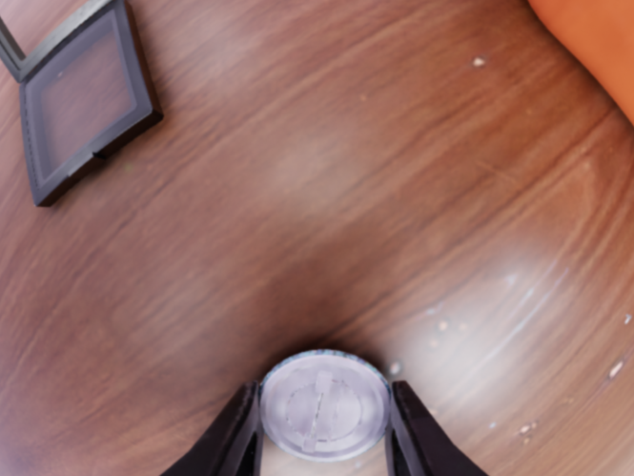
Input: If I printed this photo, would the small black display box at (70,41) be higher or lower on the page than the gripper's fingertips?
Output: Higher.
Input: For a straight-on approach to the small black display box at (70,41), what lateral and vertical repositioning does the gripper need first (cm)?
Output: Left by 11.1cm and up by 12.5cm.
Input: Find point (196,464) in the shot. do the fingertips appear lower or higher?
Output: Higher.
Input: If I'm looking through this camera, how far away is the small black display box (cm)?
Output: 8.4cm.
